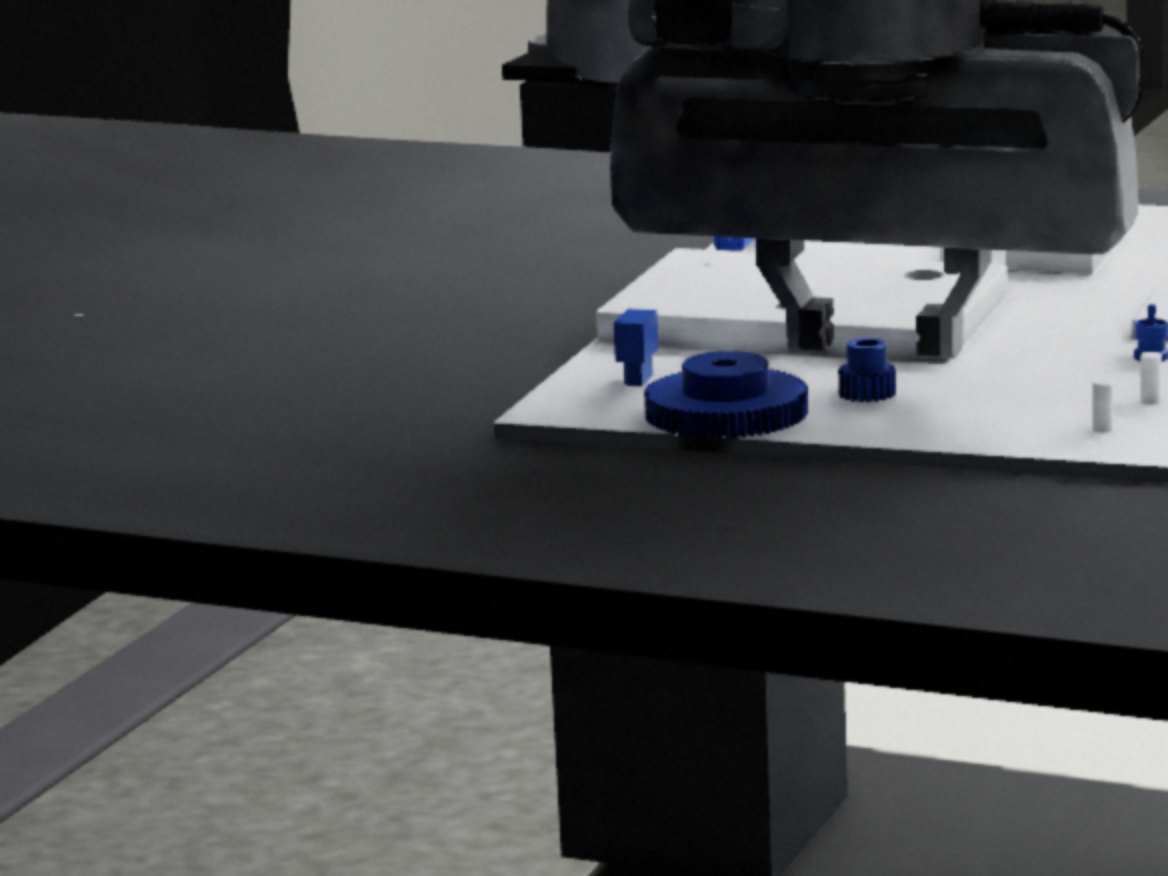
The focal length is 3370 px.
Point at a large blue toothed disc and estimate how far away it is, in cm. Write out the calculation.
Pixel: (741, 385)
Edges: (644, 394), (807, 394)
Size in pixels = 807 - 644 = 163 px
Physical size ≈ 6.3 cm
Distance = focal length · physical size / size in pixels = 3370 · 6.3 / 163 = 130.3 cm
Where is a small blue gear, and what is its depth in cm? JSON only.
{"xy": [855, 385], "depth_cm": 130.2}
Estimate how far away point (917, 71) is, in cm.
124.4
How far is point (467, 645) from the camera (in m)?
3.261
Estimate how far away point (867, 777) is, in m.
2.204
